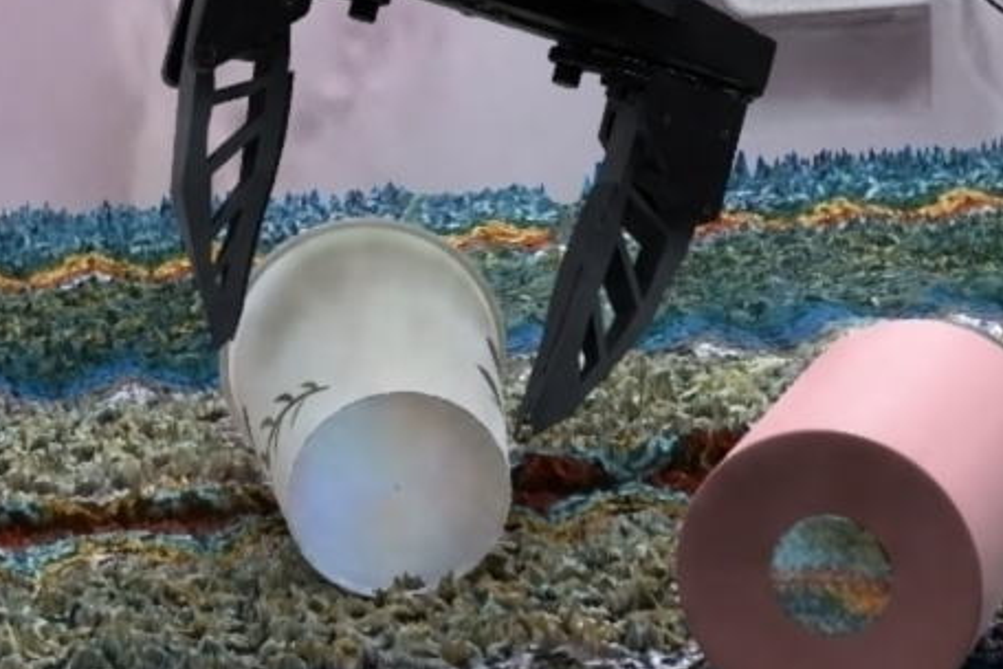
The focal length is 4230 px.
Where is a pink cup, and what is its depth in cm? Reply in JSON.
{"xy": [781, 577], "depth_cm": 89.5}
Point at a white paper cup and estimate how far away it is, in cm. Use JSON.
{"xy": [388, 331], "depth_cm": 100.2}
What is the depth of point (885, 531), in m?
0.885
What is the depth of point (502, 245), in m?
1.317
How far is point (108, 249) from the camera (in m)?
1.354
